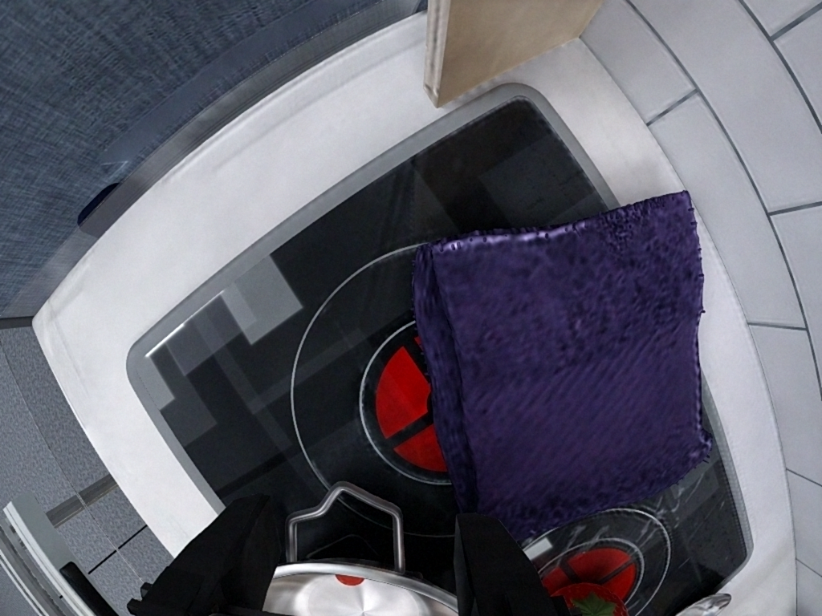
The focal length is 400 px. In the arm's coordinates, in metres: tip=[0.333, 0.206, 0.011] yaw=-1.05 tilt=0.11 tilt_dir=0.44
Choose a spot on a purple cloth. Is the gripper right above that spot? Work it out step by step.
Purple cloth: at (608, 332)
Where the gripper would land: (372, 493)
Error right in the picture ~ 0.076 m
Error up in the picture ~ 0.059 m
Picture right, in the arm's axes = (cos(yaw), sin(yaw)) = (cos(-1.05), sin(-1.05)) = (0.498, -0.867)
Picture up, in the arm's axes = (-sin(yaw), cos(yaw)) = (0.867, 0.498)
Move = error right * picture right + error up * picture up = 0.076 * (0.498, -0.867) + 0.059 * (0.867, 0.498) = (0.089, -0.037) m
Target = tip + move = (0.333, 0.206) + (0.089, -0.037) = (0.422, 0.169) m
Distance to move = sqrt(0.089**2 + (-0.037)**2) = 0.096 m
Lined up (within 0.02 m)? 0.096 >= 0.02, so no
